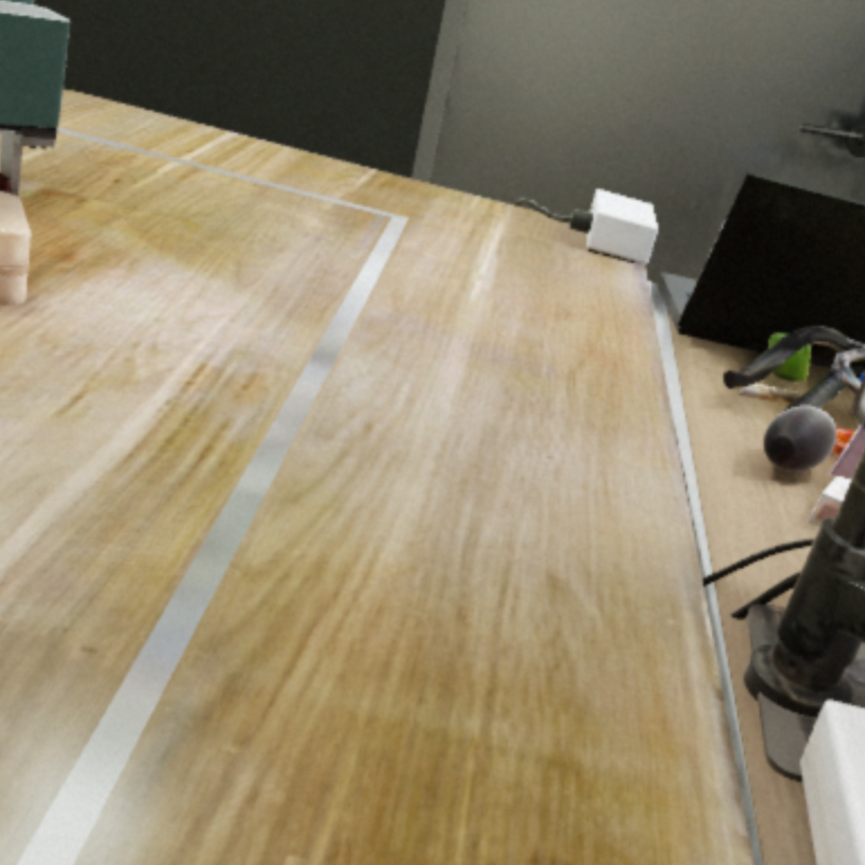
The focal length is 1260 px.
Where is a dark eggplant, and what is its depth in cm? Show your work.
Position in the image: (805, 450)
Edges: (799, 407), (799, 471)
Size in the image = 471 − 407 = 64 px
Actual size ≈ 5.3 cm
Distance = focal length × actual size / size in the image = 1260 × 5.3 / 64 = 104.3 cm
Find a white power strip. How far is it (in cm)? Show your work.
Position in the image: (632, 239)
Edges: (593, 220), (655, 238)
Size in the image = √((655 − 593)² + (238 − 220)²) = 65 px
Actual size ≈ 7.2 cm
Distance = focal length × actual size / size in the image = 1260 × 7.2 / 65 = 139.6 cm
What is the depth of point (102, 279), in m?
0.932
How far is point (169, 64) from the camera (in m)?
2.543
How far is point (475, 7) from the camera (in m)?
2.521
